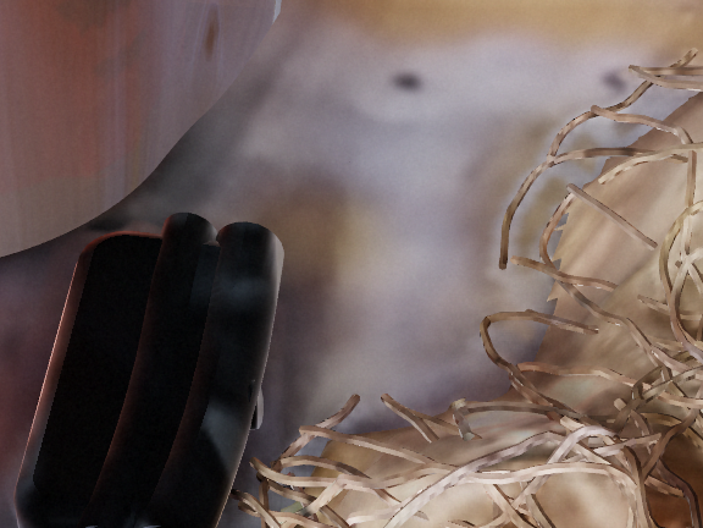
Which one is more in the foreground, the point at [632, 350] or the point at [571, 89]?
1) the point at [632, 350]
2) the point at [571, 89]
1
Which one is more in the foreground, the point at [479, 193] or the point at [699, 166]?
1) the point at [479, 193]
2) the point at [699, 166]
2
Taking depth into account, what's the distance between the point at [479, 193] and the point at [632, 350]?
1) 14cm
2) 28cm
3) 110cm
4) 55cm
1
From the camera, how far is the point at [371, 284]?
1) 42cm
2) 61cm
2
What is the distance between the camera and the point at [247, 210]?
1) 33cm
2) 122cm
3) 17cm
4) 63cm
4
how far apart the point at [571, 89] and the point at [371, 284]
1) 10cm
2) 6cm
1
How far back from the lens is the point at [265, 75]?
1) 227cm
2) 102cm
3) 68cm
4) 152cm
3
